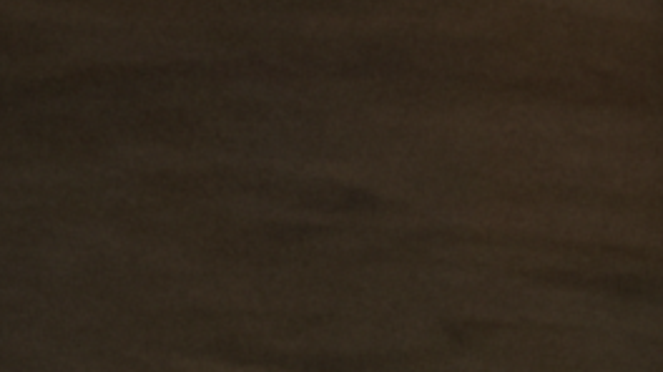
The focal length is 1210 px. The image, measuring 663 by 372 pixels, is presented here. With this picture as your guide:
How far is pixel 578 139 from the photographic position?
34.9 centimetres

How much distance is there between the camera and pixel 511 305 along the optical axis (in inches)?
13.42

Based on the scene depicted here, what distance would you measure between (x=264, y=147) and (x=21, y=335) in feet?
0.28

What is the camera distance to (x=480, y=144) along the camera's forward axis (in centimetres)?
35.2

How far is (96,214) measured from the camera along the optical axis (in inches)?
14.25

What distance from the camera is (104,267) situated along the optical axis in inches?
14.10

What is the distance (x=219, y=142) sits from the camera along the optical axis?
0.36 metres

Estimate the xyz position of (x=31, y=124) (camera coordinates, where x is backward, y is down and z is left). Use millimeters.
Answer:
(-371, -18, 87)

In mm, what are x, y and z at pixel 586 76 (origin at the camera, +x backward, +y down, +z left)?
(-353, -33, -76)

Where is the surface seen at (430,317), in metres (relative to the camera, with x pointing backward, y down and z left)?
(-0.343, 0.038, -0.028)

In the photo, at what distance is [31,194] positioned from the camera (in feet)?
1.20

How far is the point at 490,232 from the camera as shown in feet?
1.14

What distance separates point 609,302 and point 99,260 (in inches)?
5.76

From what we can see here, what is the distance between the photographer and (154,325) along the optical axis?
353 millimetres
